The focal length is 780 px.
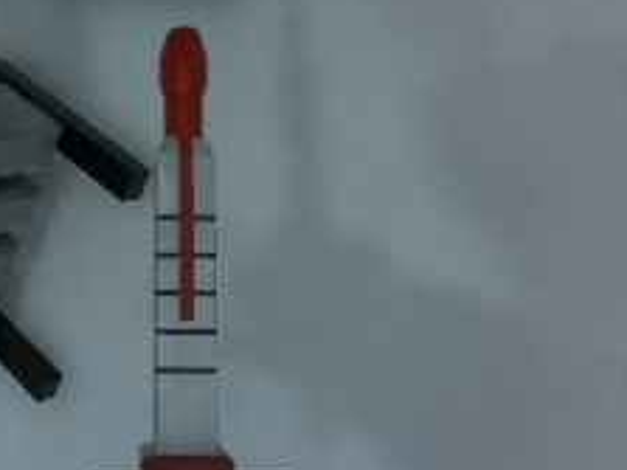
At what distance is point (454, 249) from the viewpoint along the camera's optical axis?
18.5cm

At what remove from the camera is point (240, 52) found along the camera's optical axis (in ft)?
0.655

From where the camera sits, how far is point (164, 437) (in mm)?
100

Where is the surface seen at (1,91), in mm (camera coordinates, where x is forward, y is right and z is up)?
(209, -89, 41)

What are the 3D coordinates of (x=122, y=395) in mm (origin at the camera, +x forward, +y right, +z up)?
(238, -60, -50)

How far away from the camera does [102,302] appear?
0.235 metres

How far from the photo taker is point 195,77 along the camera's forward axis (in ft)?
0.349

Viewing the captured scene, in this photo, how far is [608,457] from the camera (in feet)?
0.586

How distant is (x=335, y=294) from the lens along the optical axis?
199 mm

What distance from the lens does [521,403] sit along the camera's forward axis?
184mm

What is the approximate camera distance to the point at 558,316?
178mm
